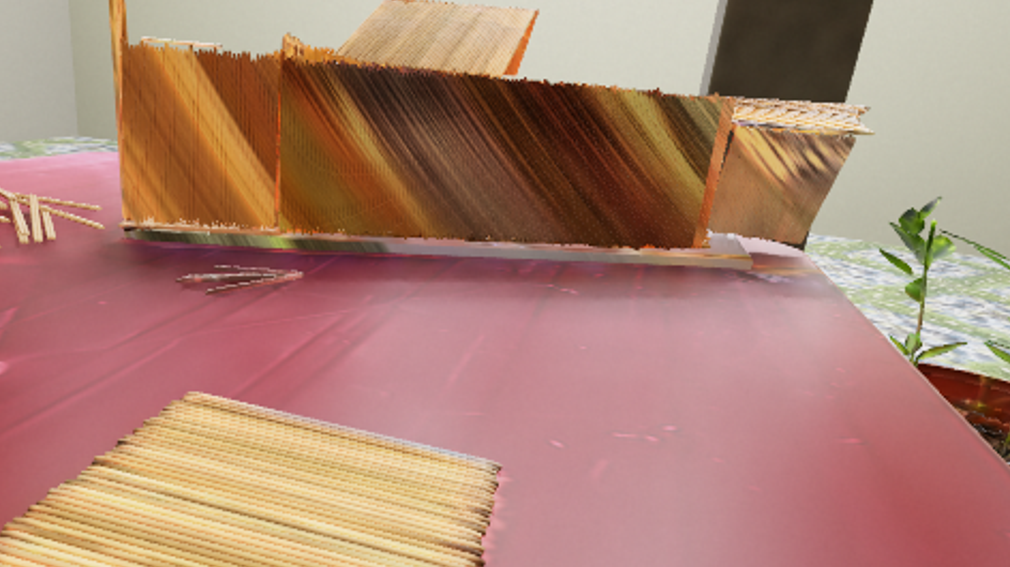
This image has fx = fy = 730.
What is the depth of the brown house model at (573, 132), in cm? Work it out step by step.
Actual size ~ 29.1 cm
Edges: (115, 112), (853, 145)
Size in the image = sqrt((853 - 115)**2 + (145 - 112)**2) = 739 px
Distance from the camera = focal length * actual size / size in the image = 730 * 29.1 / 739 = 28.7 cm
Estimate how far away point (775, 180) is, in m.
0.328
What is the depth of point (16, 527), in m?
0.104
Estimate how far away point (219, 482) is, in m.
0.121
